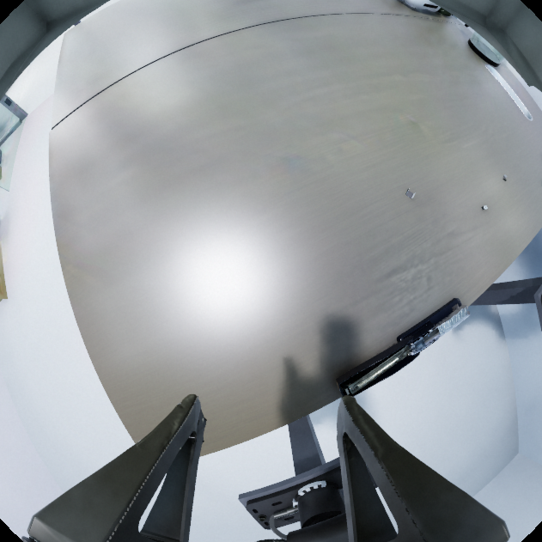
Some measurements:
* **measured distance pixel column 63, row 83 to pixel column 101, row 92 (centimetres):** 22
* **measured distance pixel column 142, row 253 to pixel column 374, row 76 (centimetres):** 51
* **measured distance pixel column 220, row 59 to pixel column 120, row 264 (centimetres):** 41
* **pixel column 142, row 253/pixel column 31, row 222 closer to camera:** pixel column 142, row 253
* **nearer item, pixel column 63, row 83 vs pixel column 120, row 264:** pixel column 120, row 264
